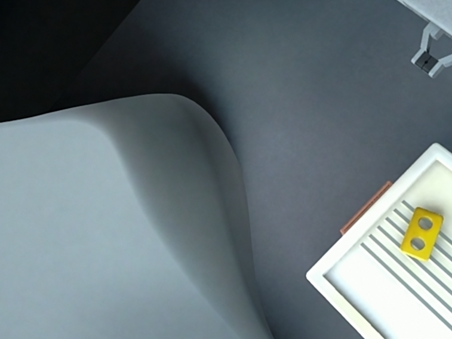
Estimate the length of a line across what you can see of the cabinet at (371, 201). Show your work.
Actual span: about 7.0 cm
Edge pixels: (341, 232), (391, 182)
Apparent span = sqrt((391 - 341)^2 + (232 - 182)^2) = 71 px
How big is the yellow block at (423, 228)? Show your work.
Actual span: about 4.5 cm
Edge pixels: (412, 257), (430, 211)
Apparent span = sqrt((430 - 412)^2 + (257 - 211)^2) = 49 px
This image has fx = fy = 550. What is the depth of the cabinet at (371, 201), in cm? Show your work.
Depth = focal length * actual span / apparent span = 550 * 7.0 / 71 = 54.2 cm
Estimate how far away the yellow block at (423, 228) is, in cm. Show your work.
Depth = focal length * actual span / apparent span = 550 * 4.5 / 49 = 50.5 cm
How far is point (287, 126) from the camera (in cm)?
77.3
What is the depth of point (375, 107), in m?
0.749
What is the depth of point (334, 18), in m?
0.819
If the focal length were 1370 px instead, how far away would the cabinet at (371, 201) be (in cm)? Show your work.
Depth = focal length * actual span / apparent span = 1370 * 7.0 / 71 = 135.1 cm
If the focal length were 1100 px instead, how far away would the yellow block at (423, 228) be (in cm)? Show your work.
Depth = focal length * actual span / apparent span = 1100 * 4.5 / 49 = 101.0 cm
